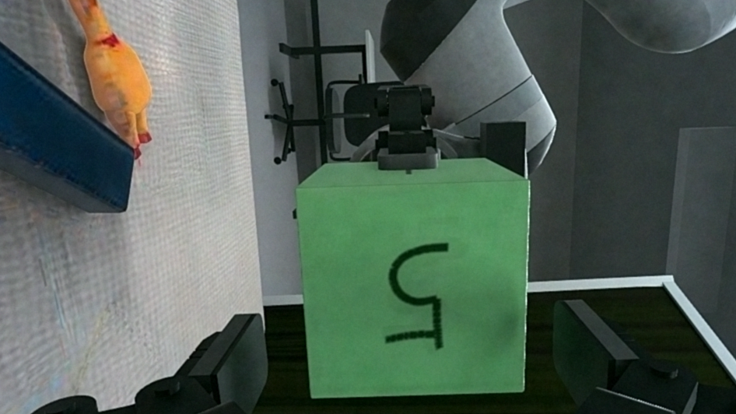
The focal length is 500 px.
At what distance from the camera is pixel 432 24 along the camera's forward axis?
0.376 m

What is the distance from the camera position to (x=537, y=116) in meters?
0.394

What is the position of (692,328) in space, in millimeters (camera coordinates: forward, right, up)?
(1264, 853, -319)

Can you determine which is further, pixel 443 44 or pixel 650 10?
pixel 650 10

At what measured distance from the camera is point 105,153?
1.280 feet

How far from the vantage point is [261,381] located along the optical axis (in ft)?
0.468

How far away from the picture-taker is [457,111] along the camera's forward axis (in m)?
0.395

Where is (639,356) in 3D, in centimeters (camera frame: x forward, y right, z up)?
(11.2, 6.3, -3.5)

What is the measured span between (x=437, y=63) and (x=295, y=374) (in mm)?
1005

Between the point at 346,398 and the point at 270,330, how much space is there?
0.343 metres

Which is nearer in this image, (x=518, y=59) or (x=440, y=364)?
(x=440, y=364)

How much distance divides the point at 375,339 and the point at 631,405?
0.286 ft

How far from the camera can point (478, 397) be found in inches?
44.01

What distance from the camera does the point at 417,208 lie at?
0.147m

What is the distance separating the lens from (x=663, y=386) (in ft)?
0.301

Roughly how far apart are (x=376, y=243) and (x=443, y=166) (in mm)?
53

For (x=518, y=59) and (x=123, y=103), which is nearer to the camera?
(x=518, y=59)
